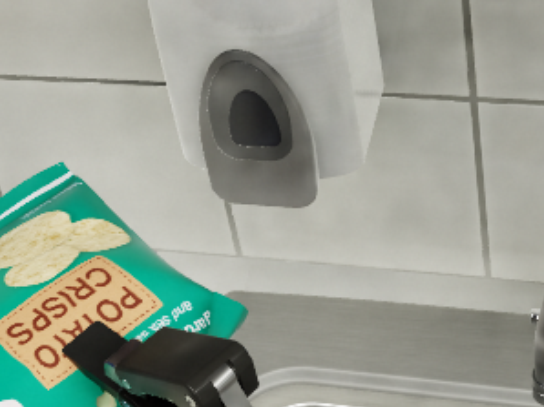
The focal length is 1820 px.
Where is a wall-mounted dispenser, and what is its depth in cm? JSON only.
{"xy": [274, 168], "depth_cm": 124.6}
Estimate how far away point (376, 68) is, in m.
1.281
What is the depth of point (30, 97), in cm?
143.8
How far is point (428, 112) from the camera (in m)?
1.316
